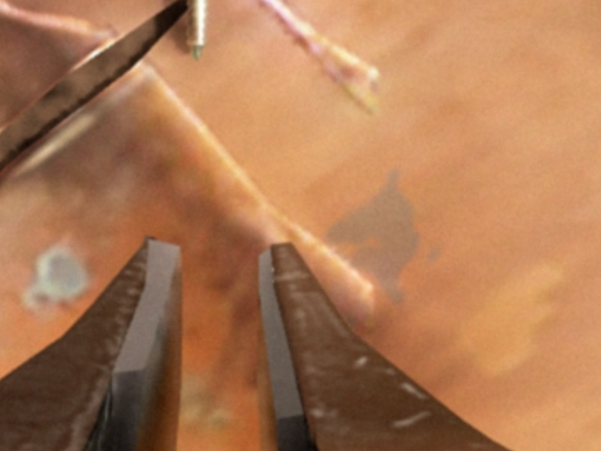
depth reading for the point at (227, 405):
23 centimeters
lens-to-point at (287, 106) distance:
21 centimeters
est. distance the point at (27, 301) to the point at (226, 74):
6 centimeters
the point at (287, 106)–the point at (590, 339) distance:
8 centimeters
